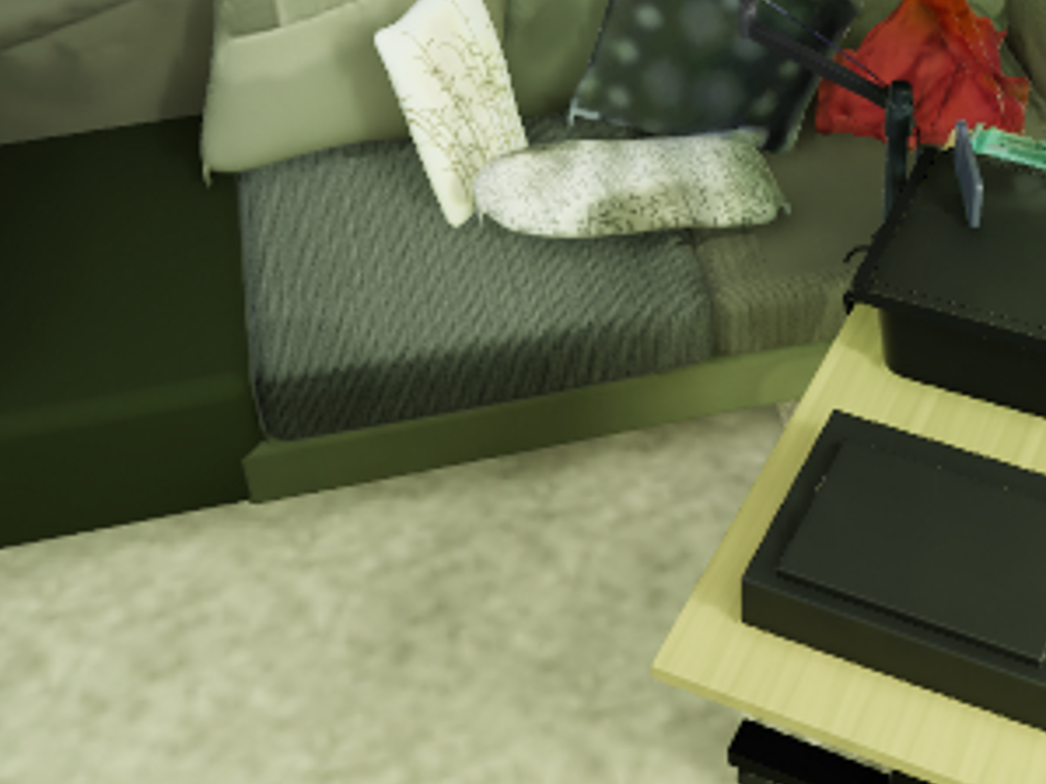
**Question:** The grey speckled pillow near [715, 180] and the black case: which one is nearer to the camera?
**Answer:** The black case

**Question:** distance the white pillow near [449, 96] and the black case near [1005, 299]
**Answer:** About 132 cm

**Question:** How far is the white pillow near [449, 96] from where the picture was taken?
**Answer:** About 336 cm

